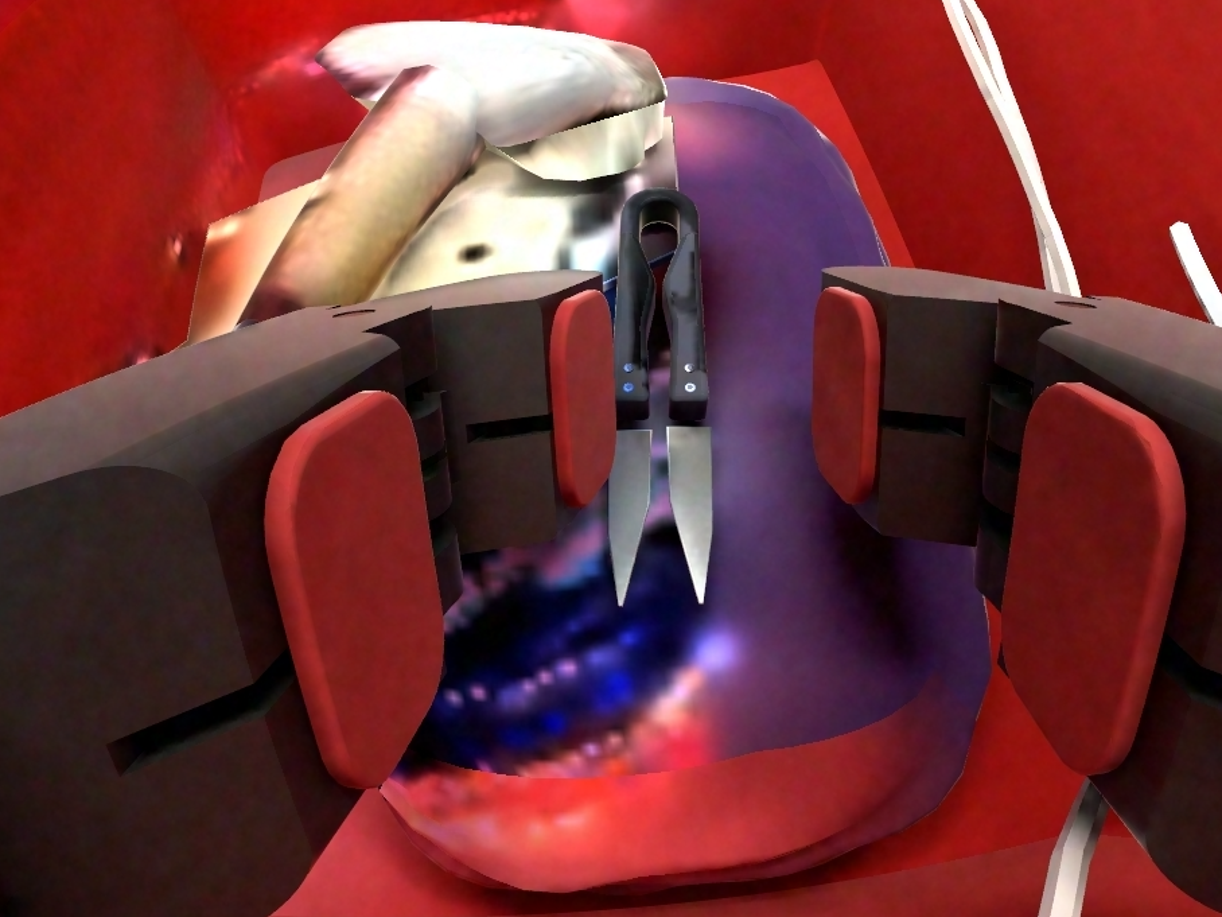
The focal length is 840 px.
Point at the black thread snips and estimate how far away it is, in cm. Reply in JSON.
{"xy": [630, 395], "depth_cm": 17.4}
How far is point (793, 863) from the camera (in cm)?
15.7
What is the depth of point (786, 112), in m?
0.249
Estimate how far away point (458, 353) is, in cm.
11.5
